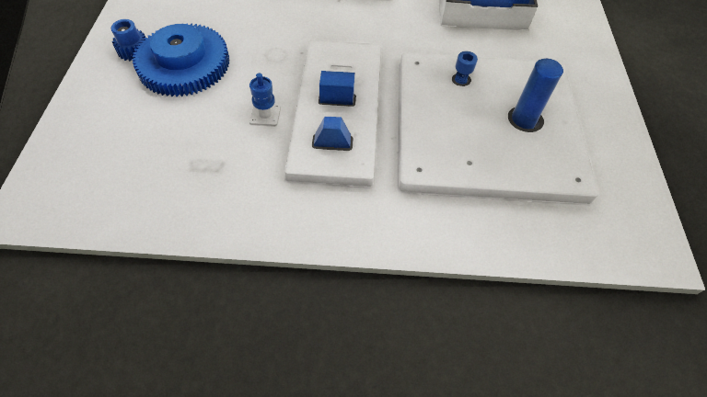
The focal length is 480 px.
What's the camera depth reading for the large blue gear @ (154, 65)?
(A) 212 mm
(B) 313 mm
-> (B)
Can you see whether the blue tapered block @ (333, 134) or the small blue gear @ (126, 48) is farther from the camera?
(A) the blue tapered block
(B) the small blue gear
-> (B)
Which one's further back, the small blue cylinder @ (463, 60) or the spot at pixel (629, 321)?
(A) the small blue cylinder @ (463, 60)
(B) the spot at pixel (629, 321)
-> (A)
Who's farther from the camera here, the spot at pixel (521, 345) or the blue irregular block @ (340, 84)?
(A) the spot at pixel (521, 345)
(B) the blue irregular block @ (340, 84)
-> (B)
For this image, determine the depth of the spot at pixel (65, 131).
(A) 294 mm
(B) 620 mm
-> (A)
